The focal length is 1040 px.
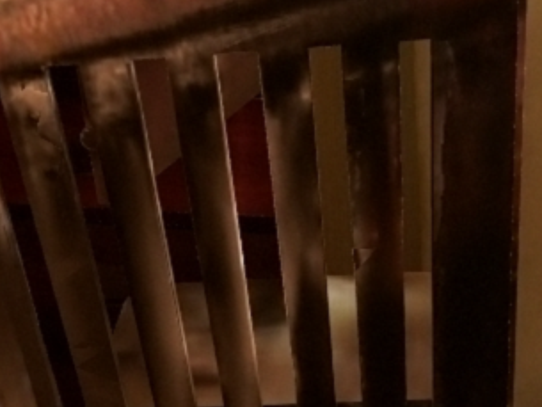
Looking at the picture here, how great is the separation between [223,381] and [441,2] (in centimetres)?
27.1

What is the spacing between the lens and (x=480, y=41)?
1.661ft

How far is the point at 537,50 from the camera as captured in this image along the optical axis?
56.87 inches

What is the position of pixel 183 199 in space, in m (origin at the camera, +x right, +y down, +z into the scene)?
(-0.092, -0.004, 1.097)

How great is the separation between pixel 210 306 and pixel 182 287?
441 millimetres

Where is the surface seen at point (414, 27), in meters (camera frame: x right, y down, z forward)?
(0.070, -0.086, 0.504)

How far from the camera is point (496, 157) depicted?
0.541 meters

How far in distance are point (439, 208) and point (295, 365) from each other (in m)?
0.138

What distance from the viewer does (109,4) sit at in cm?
50.4

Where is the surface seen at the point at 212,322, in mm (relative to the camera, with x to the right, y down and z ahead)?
(-34, 70, 611)

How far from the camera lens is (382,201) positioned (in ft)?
1.835

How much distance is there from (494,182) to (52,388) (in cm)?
29.9

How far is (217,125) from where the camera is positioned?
0.538 meters

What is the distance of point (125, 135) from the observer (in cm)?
54.4

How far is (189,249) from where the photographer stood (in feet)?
3.663

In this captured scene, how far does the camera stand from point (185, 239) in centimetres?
111.3
